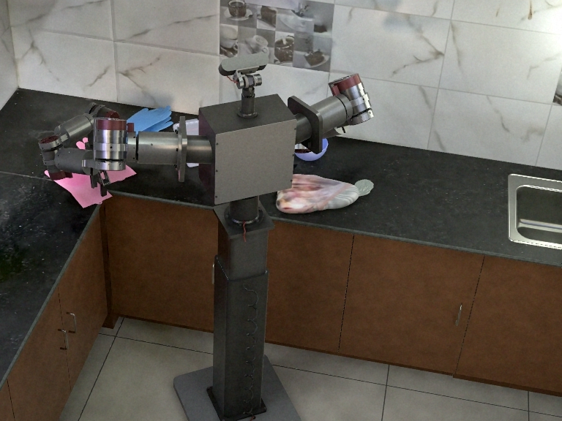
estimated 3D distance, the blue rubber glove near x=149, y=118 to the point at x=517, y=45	1.54 meters.
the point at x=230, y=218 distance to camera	3.30 meters.
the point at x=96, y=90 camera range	4.19 meters.
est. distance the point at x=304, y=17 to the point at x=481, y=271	1.21 meters.
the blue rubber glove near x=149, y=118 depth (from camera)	4.09 meters.
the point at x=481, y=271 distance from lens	3.69 meters.
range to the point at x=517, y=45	3.69 meters.
